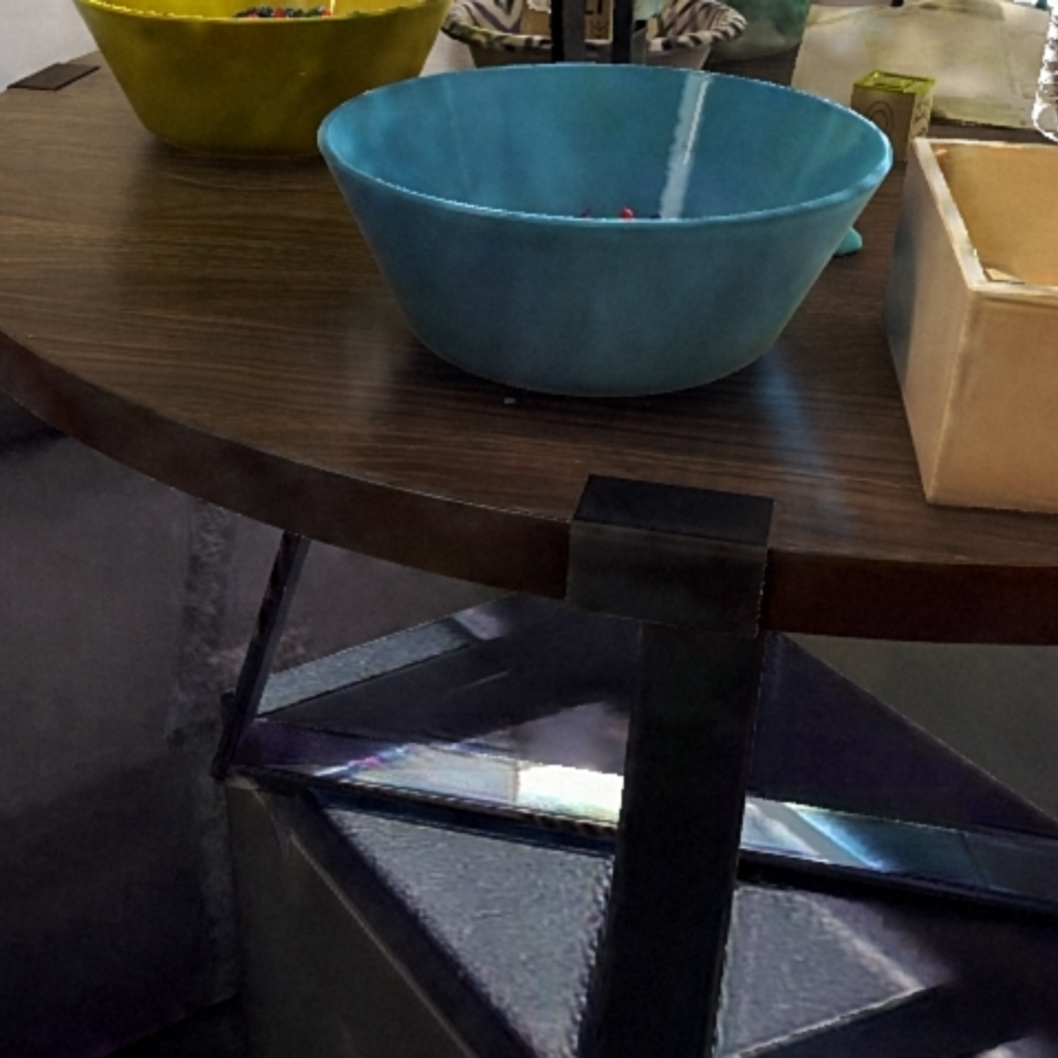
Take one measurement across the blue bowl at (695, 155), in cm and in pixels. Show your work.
Actual span ≈ 14.1 cm
Edge pixels: (359, 230), (848, 230)
Span in pixels = 848 − 359 = 489 px
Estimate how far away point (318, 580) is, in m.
1.617
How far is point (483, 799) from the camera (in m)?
0.940
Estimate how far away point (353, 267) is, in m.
0.565
